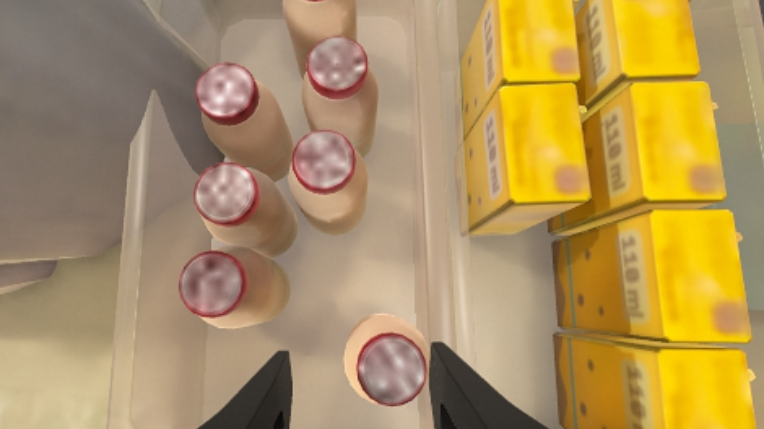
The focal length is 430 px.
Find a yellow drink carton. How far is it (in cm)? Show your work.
Pixel: (605, 400)
Edge pixels: (557, 410), (755, 422)
Size in the image = √((755 - 557)² + (422 - 410)²) = 198 px
Real size ≈ 8.4 cm
Depth = focal length · real size / size in the image = 430 · 8.4 / 198 = 18.2 cm
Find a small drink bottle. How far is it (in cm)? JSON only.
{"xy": [382, 343], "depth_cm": 15.7}
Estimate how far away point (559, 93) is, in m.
0.168
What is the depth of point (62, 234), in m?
0.208
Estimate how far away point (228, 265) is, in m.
0.164
